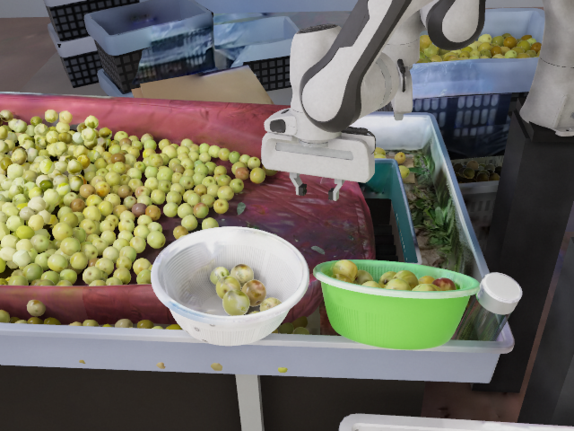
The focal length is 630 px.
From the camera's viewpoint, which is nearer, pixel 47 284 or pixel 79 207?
pixel 47 284

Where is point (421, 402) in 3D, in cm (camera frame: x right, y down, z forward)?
(26.7, 37.3, 126.4)

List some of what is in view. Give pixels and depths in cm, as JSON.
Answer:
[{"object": "clear bottle", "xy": [491, 322], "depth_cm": 100.4}]

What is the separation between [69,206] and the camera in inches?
53.91

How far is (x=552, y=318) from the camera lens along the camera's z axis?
120.6 centimetres

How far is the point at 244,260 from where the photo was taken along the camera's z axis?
1.133m

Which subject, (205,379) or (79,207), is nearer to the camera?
(205,379)

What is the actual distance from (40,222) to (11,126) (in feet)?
1.559

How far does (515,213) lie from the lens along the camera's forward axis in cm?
152.7

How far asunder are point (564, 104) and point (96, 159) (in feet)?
3.533

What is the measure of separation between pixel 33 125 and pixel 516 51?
137.0 centimetres

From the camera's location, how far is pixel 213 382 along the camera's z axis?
123.8 cm

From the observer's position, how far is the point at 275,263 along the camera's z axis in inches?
43.47

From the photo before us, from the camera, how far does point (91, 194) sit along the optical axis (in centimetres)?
140.3

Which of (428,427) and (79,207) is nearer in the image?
(428,427)

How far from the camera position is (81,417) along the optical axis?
4.287ft

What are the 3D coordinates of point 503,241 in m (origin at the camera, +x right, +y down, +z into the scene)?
(0.539, 0.064, 1.579)

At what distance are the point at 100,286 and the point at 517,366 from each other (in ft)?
4.148
